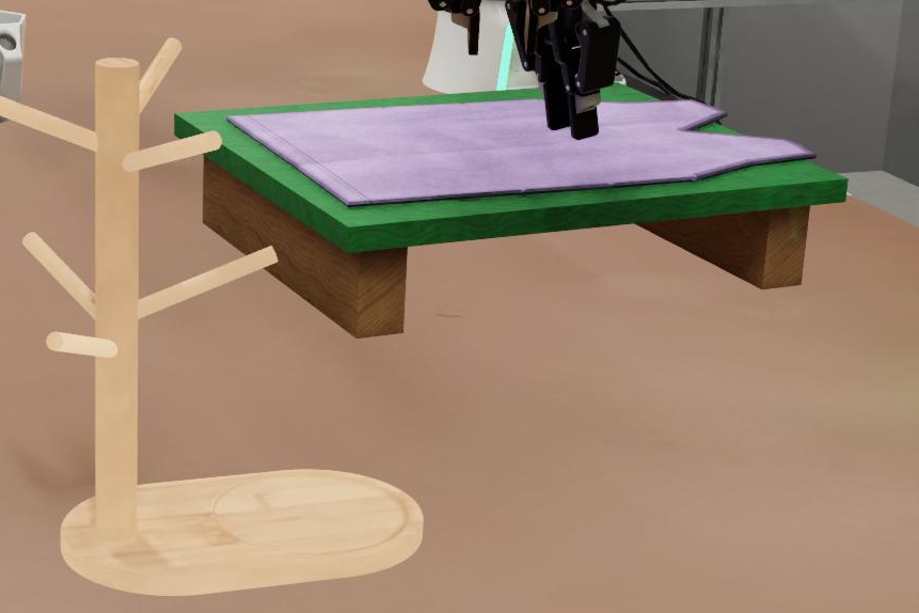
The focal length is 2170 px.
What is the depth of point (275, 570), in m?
1.242
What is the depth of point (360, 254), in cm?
162.5
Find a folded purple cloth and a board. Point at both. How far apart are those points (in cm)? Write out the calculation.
Folded purple cloth: pixel (495, 137), depth ≈ 184.2 cm
Board: pixel (274, 209), depth ≈ 176.5 cm
Difference across the image ≈ 19.5 cm
Depth difference = 184.2 − 176.5 = 7.7 cm
Total distance = √(difference across the image² + depth difference²) = √(19.5² + 7.7²) = 21.0 cm
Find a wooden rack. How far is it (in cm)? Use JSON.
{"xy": [225, 543], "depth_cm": 126.6}
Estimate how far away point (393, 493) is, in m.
1.344
